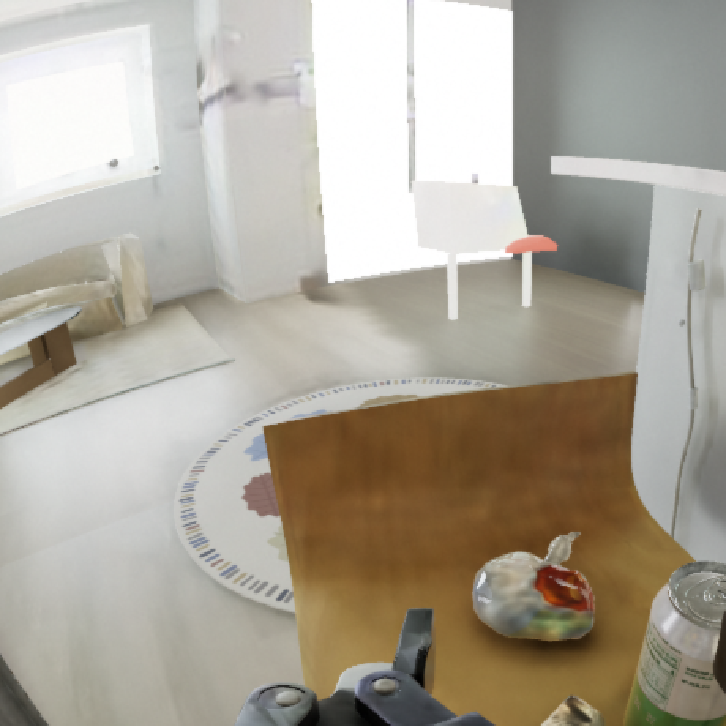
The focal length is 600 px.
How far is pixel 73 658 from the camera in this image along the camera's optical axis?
1193 millimetres

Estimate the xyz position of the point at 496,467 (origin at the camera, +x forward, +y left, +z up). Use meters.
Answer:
(0.545, -0.124, -0.096)

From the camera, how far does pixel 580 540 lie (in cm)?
50.2

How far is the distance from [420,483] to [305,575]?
0.131 meters

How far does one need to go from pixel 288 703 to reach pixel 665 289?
0.949 meters

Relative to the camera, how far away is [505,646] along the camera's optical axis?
0.396 meters

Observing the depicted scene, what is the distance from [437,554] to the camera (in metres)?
0.505

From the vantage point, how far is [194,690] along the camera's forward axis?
107.5cm

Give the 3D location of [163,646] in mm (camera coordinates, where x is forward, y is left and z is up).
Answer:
(1210, 473, -602)

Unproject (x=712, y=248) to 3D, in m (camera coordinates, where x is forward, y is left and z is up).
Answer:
(0.788, -0.498, 0.199)

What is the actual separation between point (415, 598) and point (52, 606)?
4.431ft

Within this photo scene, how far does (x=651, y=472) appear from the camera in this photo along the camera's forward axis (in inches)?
38.25

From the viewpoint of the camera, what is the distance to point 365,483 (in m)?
0.525

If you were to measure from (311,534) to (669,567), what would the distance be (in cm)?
31.9

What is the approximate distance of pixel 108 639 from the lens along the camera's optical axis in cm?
124.6

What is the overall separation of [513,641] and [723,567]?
0.616 feet

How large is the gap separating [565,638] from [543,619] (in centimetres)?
2.4

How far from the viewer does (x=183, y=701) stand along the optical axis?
1.048 metres
